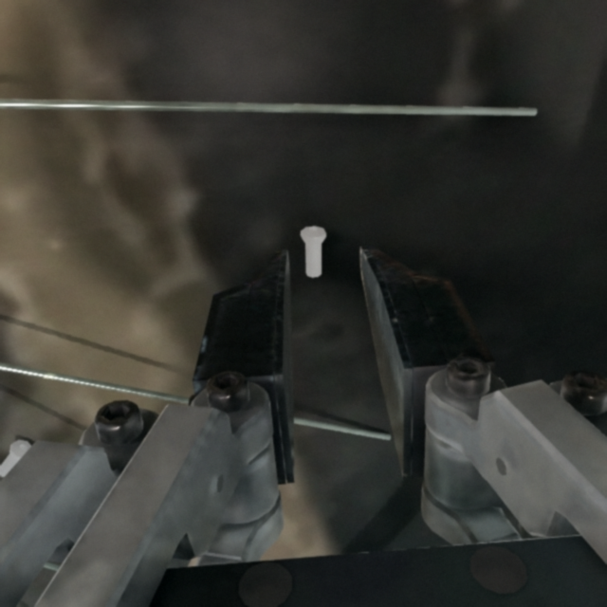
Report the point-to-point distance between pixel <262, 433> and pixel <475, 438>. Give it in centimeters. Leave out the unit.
2.5
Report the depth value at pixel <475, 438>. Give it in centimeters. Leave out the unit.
6.8
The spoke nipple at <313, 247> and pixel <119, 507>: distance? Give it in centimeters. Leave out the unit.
9.7
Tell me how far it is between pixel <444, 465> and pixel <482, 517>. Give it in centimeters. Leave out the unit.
0.9
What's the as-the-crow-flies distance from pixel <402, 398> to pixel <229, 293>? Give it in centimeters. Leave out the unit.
3.7
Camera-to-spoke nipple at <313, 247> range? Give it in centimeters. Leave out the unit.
14.1
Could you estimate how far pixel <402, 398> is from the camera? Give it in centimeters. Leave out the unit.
8.5
